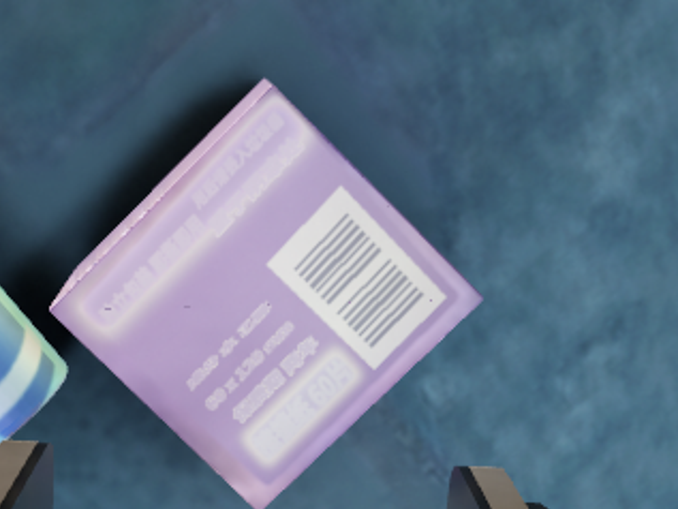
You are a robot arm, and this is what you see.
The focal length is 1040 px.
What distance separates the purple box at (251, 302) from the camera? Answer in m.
~0.227 m

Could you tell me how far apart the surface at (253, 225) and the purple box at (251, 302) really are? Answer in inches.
~0.7 in

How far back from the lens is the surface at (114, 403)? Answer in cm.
~27.4 cm

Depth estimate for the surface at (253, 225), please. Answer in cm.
~22.3 cm

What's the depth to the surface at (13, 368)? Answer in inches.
~9.1 in

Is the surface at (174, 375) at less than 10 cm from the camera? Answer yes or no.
no

